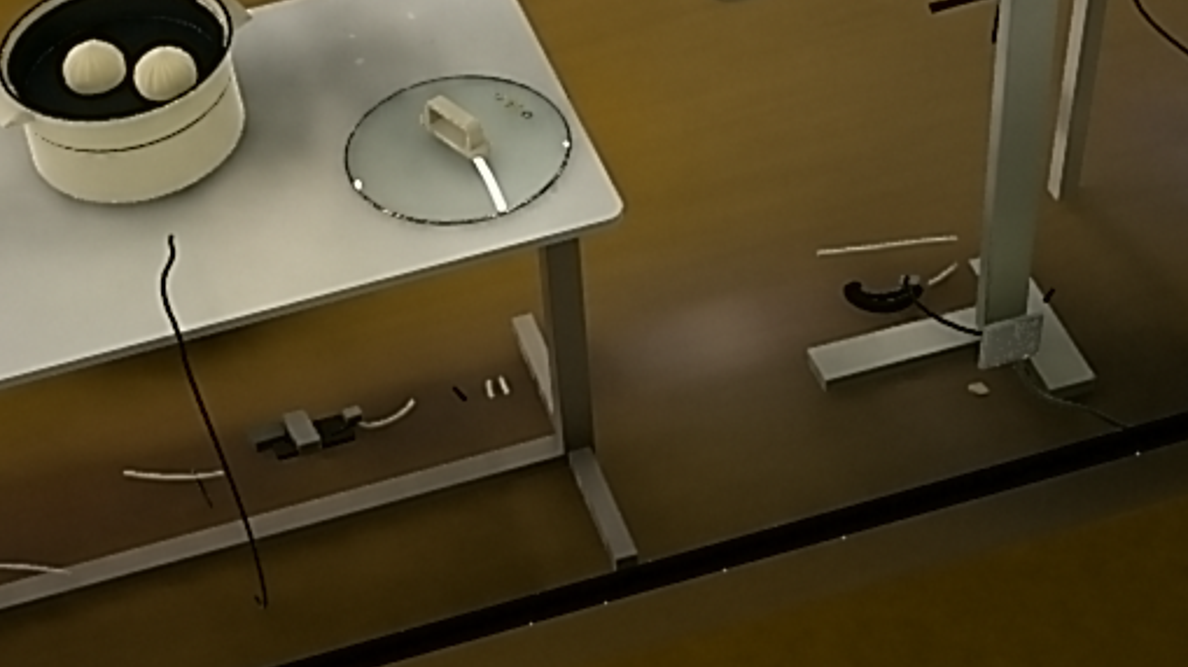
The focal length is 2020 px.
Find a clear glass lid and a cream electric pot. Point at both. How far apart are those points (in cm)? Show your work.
Clear glass lid: at (428, 129), depth ≈ 254.9 cm
Cream electric pot: at (115, 169), depth ≈ 250.9 cm
Difference in the image plane ≈ 39.3 cm
Depth difference = 254.9 - 250.9 = 4.0 cm
Total distance = sqrt(difference in the image plane^2 + depth difference^2) = sqrt(39.3^2 + 4.0^2) = 39.5 cm
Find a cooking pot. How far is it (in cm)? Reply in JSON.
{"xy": [169, 5], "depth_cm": 265.7}
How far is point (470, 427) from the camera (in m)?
3.204
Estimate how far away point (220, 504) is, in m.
3.154
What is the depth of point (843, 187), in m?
3.494
